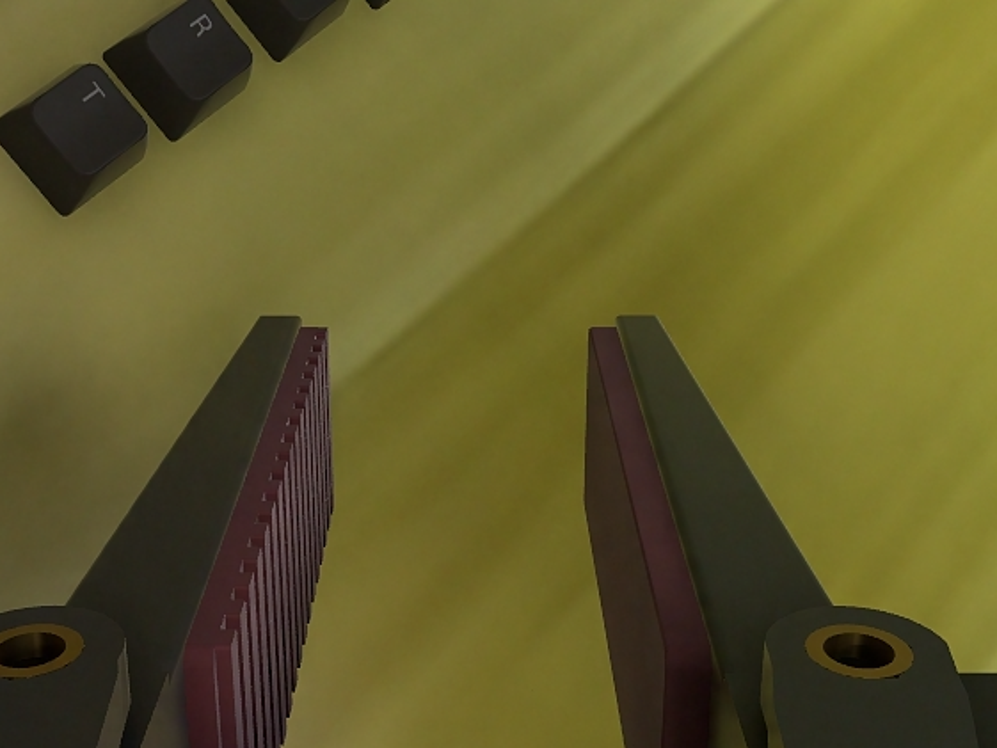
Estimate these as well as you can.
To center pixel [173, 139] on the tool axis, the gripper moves 5 centimeters left and 1 centimeter up.
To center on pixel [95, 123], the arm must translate left.
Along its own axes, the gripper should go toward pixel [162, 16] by 5 centimeters left and 3 centimeters up.
